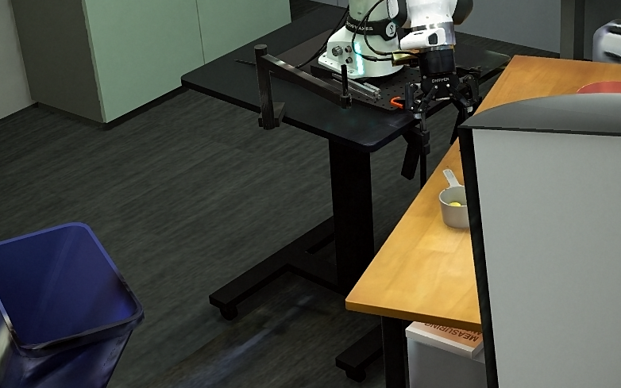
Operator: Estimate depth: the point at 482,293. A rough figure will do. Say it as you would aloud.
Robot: One hundred twenty-one centimetres
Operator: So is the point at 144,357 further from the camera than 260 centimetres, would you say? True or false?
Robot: True
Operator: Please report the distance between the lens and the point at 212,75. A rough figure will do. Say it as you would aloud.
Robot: Three hundred twenty-three centimetres
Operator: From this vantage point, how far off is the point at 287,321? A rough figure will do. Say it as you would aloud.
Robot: Three hundred fifty-seven centimetres
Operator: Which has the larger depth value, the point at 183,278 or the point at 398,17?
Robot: The point at 183,278
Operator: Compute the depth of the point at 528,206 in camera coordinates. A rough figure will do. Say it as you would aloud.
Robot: One hundred twelve centimetres
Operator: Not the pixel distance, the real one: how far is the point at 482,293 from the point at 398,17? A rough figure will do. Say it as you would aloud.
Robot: One hundred forty-seven centimetres
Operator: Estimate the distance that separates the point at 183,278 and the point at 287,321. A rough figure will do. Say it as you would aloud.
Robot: Forty-two centimetres
